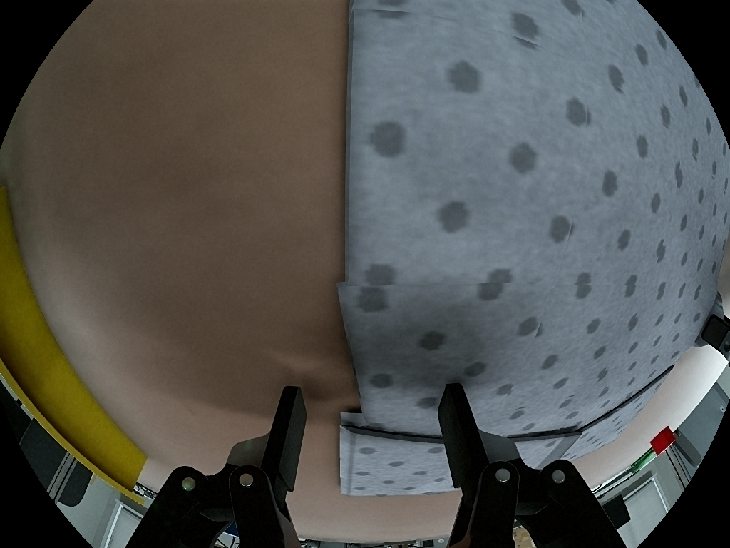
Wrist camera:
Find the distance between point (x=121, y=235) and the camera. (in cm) 7.2 cm
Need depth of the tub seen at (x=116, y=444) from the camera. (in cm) 16.1 cm
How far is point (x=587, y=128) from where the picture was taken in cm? 5.0 cm
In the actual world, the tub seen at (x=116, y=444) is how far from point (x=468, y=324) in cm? 37.1 cm
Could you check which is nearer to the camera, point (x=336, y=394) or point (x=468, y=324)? Point (x=468, y=324)
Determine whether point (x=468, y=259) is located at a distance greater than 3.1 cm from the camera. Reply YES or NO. YES
